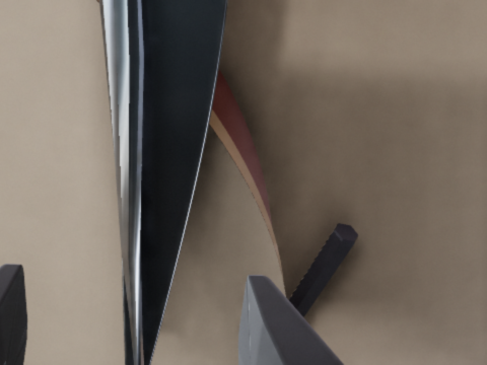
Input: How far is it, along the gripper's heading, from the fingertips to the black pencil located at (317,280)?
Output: 6.7 cm
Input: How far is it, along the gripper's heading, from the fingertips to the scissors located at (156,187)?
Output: 2.5 cm
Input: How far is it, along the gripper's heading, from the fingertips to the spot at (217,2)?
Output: 2.5 cm
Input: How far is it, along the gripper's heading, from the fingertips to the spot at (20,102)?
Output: 3.0 cm
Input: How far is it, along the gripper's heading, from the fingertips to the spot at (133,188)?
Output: 2.2 cm
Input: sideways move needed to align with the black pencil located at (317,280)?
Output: 4.5 cm to the right
